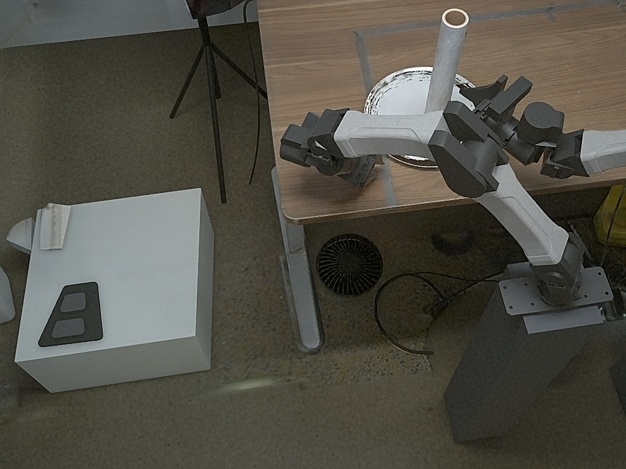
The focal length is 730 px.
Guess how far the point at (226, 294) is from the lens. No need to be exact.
about 8 feet
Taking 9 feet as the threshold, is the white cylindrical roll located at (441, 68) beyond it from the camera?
no
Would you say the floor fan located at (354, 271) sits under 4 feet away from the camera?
no
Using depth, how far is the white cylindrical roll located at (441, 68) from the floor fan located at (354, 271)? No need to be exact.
about 3 feet
